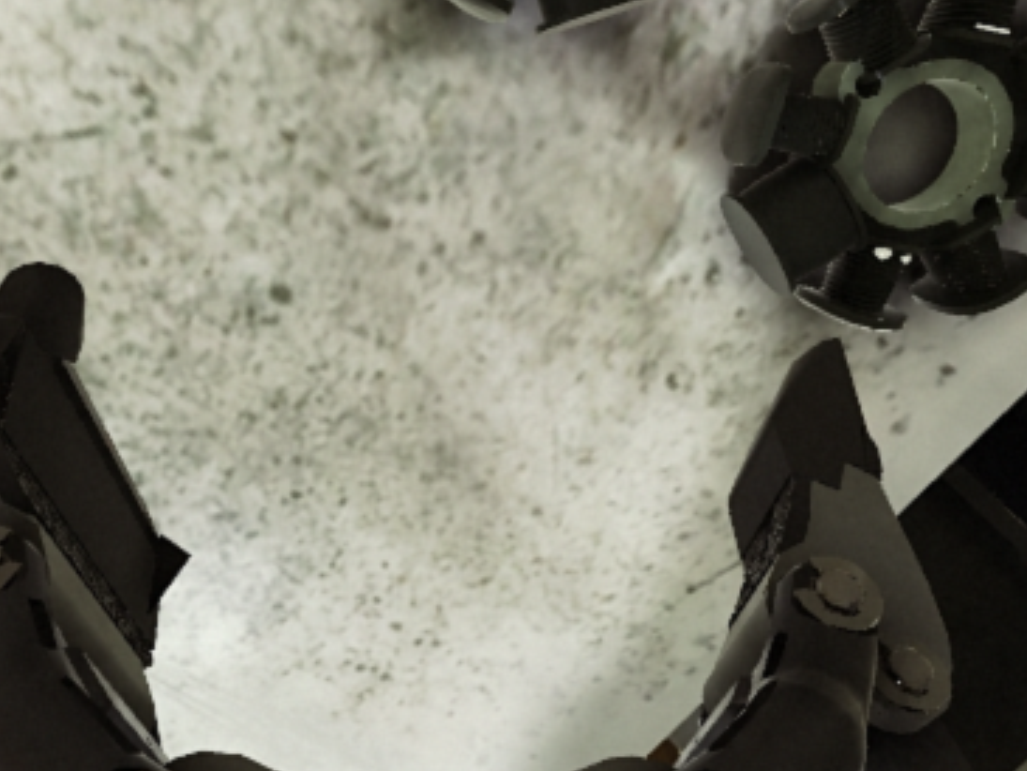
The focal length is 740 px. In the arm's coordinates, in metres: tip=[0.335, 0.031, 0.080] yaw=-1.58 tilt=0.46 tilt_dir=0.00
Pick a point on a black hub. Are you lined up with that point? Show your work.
Black hub: pixel (1005, 142)
Spot straight below the gripper: (446, 255)
Error right in the picture: about 0.129 m
Error up in the picture: about 0.028 m
Picture right, in the arm's axes = (cos(yaw), sin(yaw)) = (cos(-1.58), sin(-1.58)) = (-0.009, -1.000)
Picture up, in the arm's axes = (-sin(yaw), cos(yaw)) = (1.000, -0.009)
Move = error right * picture right + error up * picture up = 0.129 * (-0.009, -1.000) + 0.028 * (1.000, -0.009) = (0.027, -0.129) m
Target = tip + move = (0.335, 0.031) + (0.027, -0.129) = (0.362, -0.098) m
Distance to move = sqrt(0.027^2 + (-0.129)^2) = 0.132 m
Lined up (within 0.02 m)? 0.132 >= 0.02, so no
